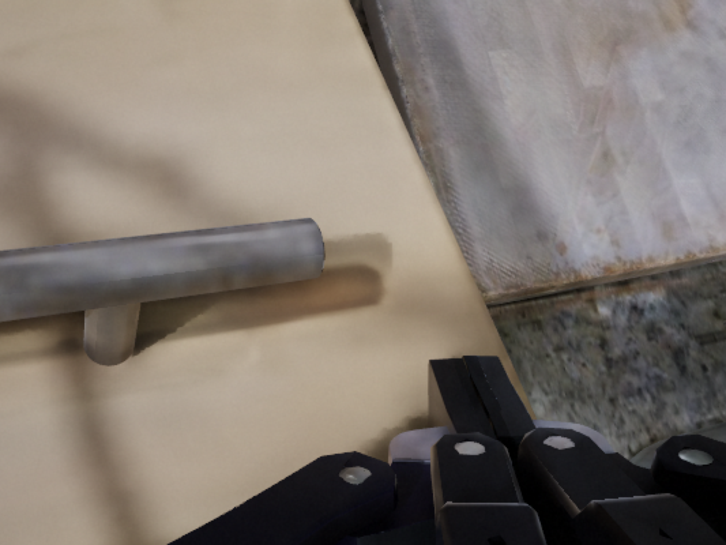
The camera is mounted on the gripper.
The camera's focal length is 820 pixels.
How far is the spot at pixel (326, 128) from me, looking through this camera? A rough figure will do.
roughly 0.21 m
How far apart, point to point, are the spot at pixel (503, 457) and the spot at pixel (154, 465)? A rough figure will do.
roughly 0.07 m
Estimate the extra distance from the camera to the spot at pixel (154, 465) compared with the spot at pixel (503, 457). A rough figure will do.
roughly 0.03 m
